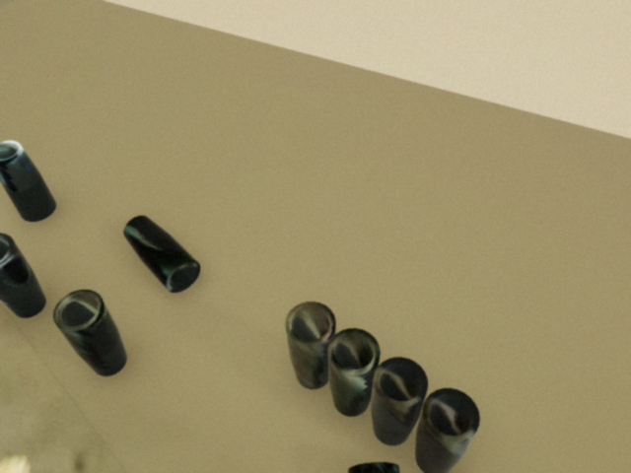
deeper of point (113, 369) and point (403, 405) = point (113, 369)
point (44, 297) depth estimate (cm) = 35.1
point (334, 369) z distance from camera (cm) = 26.6
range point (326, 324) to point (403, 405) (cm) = 5.7
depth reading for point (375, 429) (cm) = 28.9
